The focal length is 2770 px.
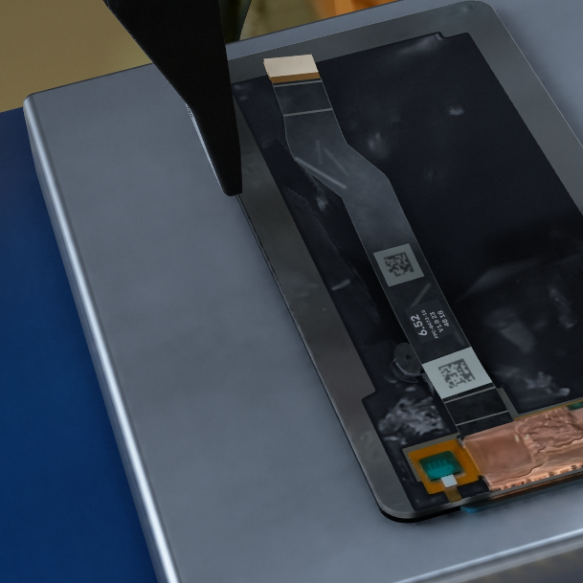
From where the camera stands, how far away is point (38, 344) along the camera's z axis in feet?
1.981

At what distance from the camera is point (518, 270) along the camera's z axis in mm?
565

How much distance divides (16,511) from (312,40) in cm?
14.0

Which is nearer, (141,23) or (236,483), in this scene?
(141,23)

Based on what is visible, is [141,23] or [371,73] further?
[371,73]

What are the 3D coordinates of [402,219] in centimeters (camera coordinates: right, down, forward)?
(2.2, -1.5, 56.1)

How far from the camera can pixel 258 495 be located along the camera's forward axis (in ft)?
1.727

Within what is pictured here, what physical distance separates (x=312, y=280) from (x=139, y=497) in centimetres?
6.4

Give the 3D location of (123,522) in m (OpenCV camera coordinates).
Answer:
(-0.034, 0.046, 0.558)

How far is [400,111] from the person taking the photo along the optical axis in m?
0.612

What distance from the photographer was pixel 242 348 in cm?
56.0

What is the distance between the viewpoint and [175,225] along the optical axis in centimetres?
59.3

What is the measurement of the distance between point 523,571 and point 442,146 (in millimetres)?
123

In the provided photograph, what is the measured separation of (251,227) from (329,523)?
9.1 centimetres

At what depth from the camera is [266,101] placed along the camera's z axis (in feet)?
2.034

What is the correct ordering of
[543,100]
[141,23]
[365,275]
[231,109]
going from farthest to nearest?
1. [543,100]
2. [365,275]
3. [231,109]
4. [141,23]

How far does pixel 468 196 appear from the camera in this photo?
586 mm
